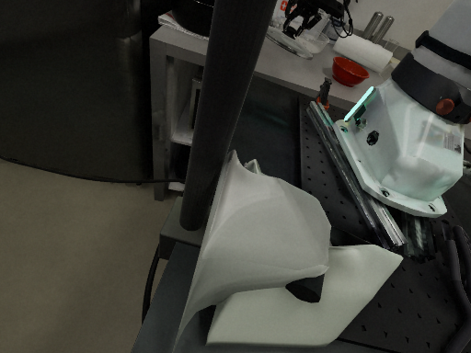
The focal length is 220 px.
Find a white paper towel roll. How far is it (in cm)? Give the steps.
Location: (377, 57)
Opposite edges: (337, 39), (387, 63)
Span in pixels = sqrt((387 - 337)^2 + (63 - 39)^2) = 55 px
Actual span ≈ 27.9 cm
Distance from the camera = focal length * actual span / span in pixels = 220 * 27.9 / 55 = 111.6 cm
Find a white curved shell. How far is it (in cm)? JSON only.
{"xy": [238, 272], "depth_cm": 15.2}
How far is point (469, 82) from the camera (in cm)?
27.0
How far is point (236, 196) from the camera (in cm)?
16.2
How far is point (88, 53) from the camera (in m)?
0.762
